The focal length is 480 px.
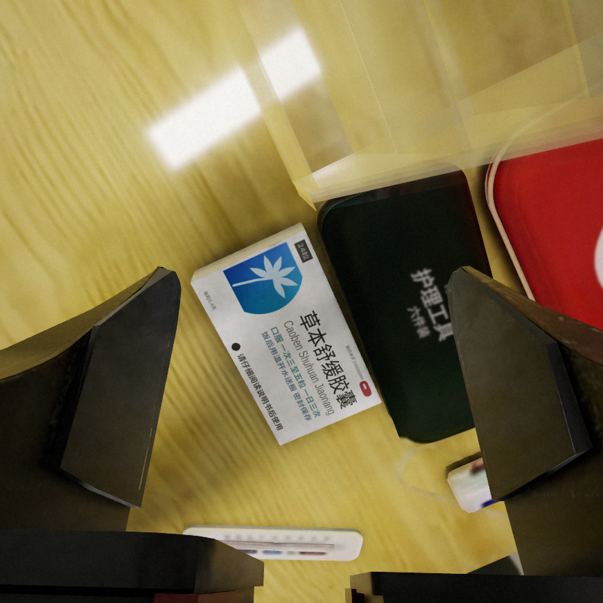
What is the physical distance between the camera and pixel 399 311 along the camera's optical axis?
0.288 m

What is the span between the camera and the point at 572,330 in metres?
0.094

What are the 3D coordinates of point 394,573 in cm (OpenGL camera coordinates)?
(1.4, -4.0, -7.3)

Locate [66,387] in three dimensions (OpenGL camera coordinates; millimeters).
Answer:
(-45, -16, -89)

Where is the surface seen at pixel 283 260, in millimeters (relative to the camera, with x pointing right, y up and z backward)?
(-11, 24, -278)

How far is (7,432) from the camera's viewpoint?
7.2 centimetres

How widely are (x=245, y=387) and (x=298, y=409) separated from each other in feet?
0.138

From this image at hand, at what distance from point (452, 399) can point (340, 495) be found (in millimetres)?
124

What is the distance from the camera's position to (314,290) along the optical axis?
11.26 inches

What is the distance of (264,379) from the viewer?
30.4cm

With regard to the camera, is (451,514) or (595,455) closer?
(595,455)

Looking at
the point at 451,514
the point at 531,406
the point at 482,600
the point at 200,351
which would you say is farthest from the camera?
the point at 451,514

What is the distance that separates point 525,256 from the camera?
283mm

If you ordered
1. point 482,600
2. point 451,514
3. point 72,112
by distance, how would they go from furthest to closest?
point 451,514, point 72,112, point 482,600

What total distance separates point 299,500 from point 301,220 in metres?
0.216

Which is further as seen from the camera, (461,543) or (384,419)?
(461,543)

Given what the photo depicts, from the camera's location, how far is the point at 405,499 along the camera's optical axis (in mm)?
380

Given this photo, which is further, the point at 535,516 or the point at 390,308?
the point at 390,308

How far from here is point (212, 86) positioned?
26.1 cm

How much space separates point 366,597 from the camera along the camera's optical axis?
92 mm

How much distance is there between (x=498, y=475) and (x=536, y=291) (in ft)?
0.678

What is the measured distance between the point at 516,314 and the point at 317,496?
1.003ft

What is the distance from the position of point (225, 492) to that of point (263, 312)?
0.158 metres
